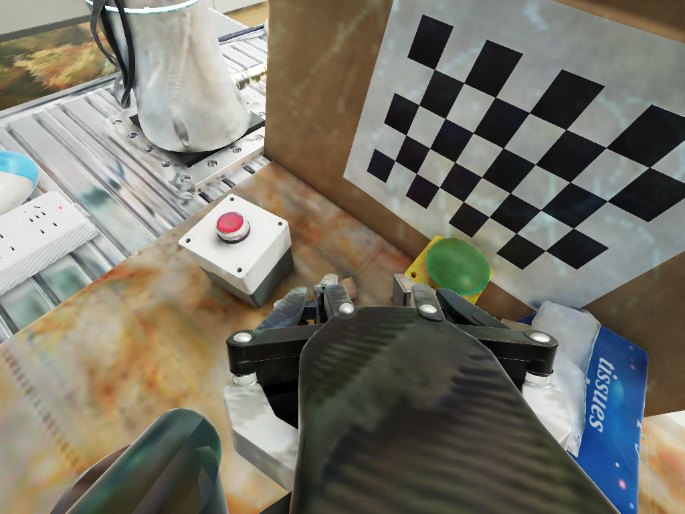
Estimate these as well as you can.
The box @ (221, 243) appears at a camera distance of 24 cm.
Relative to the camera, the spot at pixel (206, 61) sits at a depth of 32 cm.
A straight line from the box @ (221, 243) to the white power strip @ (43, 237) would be 23 cm long.
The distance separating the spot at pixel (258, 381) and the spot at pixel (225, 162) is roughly 38 cm.
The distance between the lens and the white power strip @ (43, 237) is 29 cm.
